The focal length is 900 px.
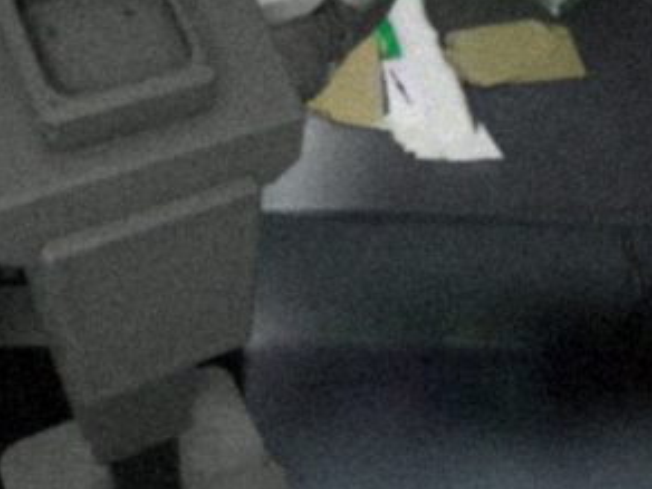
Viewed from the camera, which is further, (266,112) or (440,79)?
(440,79)

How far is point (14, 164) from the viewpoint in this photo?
635mm

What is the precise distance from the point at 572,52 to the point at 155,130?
1.510 metres

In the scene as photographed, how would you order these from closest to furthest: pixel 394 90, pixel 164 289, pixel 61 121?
1. pixel 61 121
2. pixel 164 289
3. pixel 394 90

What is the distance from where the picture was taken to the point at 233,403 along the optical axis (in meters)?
1.960

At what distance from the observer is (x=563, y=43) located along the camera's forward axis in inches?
78.15

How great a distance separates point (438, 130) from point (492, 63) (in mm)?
242

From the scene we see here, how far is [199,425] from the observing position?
6.318 feet

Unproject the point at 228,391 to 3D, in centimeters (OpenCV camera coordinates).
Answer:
(-20.9, 31.8, 197.3)

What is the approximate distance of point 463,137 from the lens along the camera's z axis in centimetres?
180.0

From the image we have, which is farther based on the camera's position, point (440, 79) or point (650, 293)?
point (650, 293)

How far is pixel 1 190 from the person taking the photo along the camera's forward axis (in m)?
0.625

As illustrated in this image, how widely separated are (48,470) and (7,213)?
134.5 cm

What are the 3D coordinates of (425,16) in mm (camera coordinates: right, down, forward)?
(221, -507, 1979)

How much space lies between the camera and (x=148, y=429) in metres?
1.451

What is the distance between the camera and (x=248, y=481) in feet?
5.625

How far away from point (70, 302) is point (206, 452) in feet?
3.999
